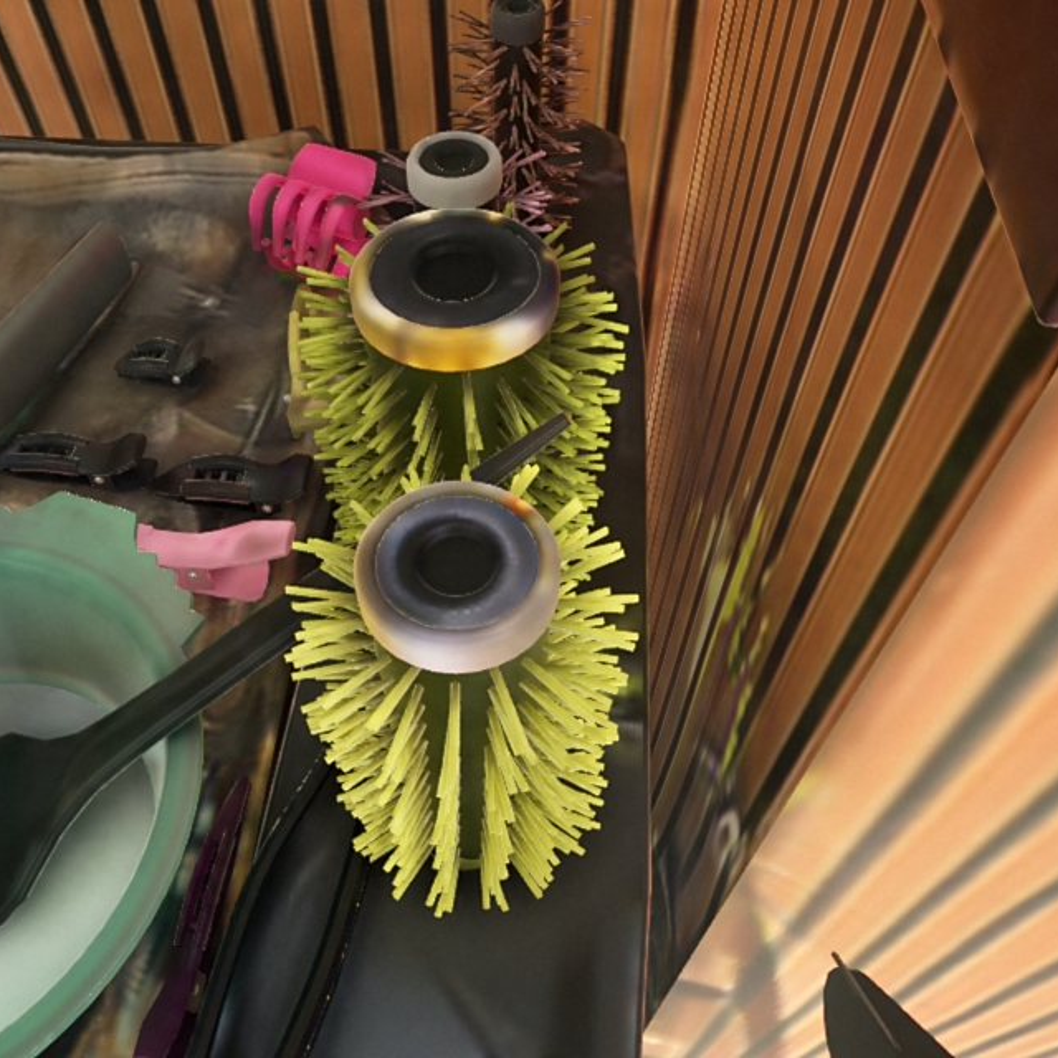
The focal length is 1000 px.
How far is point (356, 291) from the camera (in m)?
0.186
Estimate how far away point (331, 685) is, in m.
0.185
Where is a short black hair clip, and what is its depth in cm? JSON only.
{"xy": [174, 359], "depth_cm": 34.3}
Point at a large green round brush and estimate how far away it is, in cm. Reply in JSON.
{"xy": [437, 377], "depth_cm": 18.6}
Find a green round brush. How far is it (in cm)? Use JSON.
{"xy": [463, 685], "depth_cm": 14.8}
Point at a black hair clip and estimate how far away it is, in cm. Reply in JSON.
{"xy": [121, 468], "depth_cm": 30.7}
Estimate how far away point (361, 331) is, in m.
0.189
